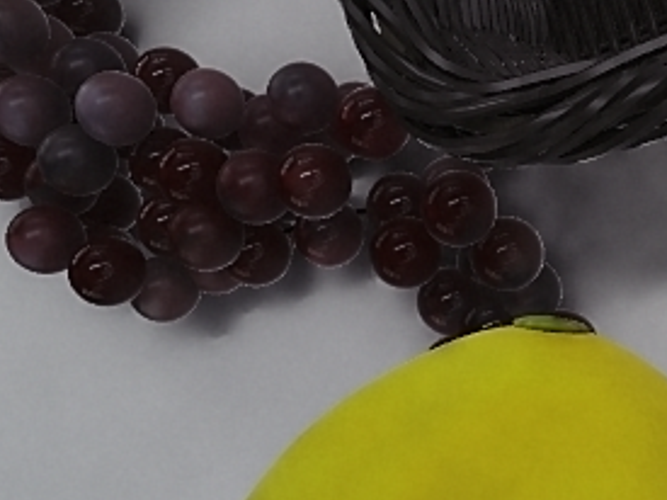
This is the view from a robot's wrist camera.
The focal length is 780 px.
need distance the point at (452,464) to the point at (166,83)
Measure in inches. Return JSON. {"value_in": 7.7}
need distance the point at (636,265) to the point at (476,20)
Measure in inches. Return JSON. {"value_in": 3.3}
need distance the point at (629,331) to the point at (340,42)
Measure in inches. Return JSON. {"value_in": 4.9}
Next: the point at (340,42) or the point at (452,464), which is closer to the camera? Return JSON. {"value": "point at (452,464)"}
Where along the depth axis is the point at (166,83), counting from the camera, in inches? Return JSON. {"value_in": 9.3}
